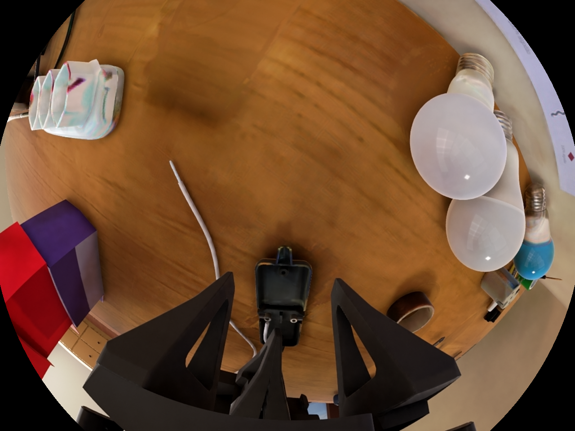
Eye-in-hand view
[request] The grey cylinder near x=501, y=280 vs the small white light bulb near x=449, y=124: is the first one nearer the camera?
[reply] No
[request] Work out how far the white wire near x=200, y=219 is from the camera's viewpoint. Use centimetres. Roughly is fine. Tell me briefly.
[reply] About 12cm.
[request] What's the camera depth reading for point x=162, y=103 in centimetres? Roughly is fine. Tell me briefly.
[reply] 9cm from the camera.
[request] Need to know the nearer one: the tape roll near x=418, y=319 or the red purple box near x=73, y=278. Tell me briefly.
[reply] The red purple box, it seems.
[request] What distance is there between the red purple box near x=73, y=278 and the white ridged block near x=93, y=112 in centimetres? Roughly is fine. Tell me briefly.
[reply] Roughly 13cm in a straight line.
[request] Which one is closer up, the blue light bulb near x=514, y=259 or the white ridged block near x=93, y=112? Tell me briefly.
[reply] It looks like the white ridged block is nearer.
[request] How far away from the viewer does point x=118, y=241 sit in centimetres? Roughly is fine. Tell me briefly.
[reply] It's roughly 13cm from the lens.
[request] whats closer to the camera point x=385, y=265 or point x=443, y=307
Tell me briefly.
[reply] point x=385, y=265
